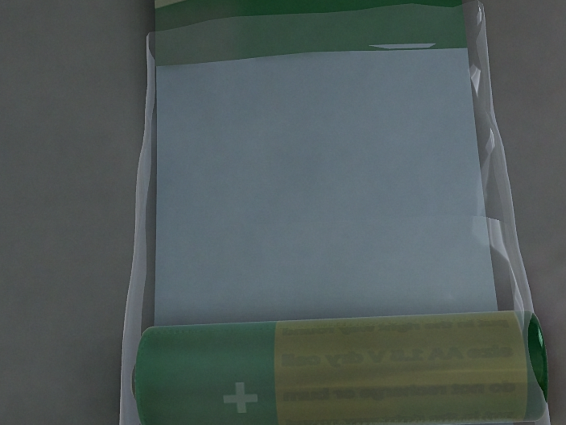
Query: How much farther off is the point at (278, 10) than the point at (545, 397)?
Result: 34 mm
Query: the depth at the point at (530, 343)?
Result: 98 mm
Query: what is distance of the point at (280, 10) to the camera
Result: 132 mm
Query: How far back from the lens is the point at (243, 6)?
Result: 132 mm
Query: What's the distance to the point at (237, 6) from the camera position?
Result: 133 mm
Query: How much is the distance from the point at (280, 10) to the point at (167, 28)?
Result: 18 mm
Query: Say how far the point at (545, 397) is from the point at (243, 6).
Result: 73 mm
Query: how far apart the point at (237, 6) and the point at (278, 10)
Result: 6 mm
